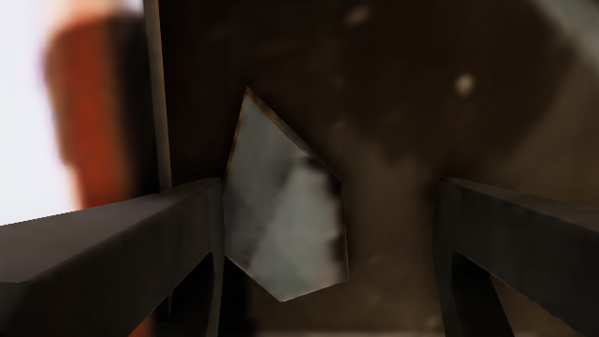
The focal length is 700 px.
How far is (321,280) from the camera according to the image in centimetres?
12.5

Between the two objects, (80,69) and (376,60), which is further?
(376,60)

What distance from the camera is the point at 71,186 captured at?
91 mm

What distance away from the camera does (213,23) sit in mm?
107

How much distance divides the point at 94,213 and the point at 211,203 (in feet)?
0.103

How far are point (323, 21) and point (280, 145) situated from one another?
0.82 inches

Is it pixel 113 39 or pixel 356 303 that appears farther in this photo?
pixel 356 303

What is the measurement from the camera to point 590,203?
0.120 meters

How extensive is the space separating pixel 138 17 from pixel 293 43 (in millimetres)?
34

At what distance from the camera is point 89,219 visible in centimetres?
6.7

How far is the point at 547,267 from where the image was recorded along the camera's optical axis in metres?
0.070

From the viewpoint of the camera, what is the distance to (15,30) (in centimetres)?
8.1

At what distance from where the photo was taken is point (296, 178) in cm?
11.5

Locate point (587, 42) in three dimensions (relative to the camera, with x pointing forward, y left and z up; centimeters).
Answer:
(10.8, -4.4, 1.9)

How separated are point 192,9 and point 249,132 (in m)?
0.021

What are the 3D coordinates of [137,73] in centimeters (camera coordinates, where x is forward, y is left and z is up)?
(8.2, 1.9, 1.1)

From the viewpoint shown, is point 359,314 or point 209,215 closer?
point 209,215

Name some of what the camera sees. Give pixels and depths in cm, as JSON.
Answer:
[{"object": "chip", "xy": [294, 251], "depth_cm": 12.2}]
